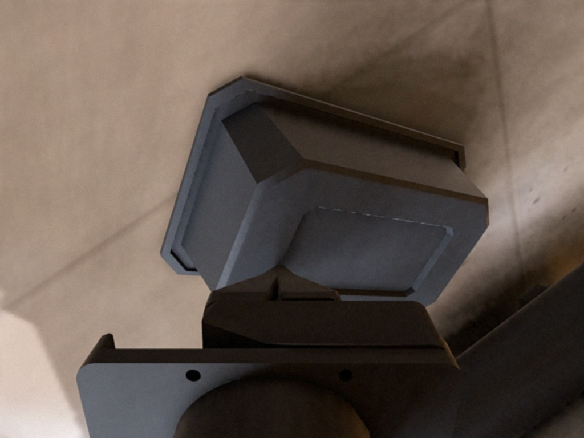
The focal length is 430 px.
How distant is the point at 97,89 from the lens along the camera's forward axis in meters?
0.191

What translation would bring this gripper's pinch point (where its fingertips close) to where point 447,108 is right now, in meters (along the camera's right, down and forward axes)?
(0.103, -0.098, 0.051)

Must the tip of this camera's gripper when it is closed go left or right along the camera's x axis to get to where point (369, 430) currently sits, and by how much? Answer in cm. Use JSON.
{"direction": "right", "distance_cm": 2.8}

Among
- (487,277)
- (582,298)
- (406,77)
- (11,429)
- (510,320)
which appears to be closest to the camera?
(406,77)

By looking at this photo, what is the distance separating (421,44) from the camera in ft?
0.777

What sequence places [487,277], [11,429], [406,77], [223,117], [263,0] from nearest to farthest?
[263,0] → [223,117] → [406,77] → [11,429] → [487,277]

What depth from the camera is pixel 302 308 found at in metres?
0.134

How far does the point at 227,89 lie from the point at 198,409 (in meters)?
0.147

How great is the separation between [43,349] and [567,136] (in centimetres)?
39.3

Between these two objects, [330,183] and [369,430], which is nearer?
[369,430]

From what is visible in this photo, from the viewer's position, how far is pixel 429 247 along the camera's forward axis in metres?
0.257

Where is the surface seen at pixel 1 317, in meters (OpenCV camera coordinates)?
(-0.161, 0.055, 0.240)

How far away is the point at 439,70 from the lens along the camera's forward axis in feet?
0.823

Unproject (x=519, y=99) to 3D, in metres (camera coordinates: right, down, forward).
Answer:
(0.151, -0.079, 0.287)

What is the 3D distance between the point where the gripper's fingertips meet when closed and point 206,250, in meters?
0.040

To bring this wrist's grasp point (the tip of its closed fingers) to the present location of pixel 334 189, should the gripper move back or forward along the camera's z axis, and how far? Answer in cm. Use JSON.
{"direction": "back", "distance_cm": 1.9}

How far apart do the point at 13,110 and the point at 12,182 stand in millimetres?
36

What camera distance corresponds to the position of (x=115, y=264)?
247 millimetres

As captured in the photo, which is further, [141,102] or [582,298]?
[582,298]

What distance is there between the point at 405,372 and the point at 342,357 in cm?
1.7

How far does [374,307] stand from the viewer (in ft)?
0.441

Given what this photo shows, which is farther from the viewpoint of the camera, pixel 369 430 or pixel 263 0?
pixel 263 0

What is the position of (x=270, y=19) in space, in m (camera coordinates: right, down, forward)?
(-0.010, -0.093, 0.200)

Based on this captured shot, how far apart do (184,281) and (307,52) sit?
155mm

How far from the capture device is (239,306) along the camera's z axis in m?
0.135

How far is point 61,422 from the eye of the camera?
0.307m

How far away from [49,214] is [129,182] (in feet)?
0.137
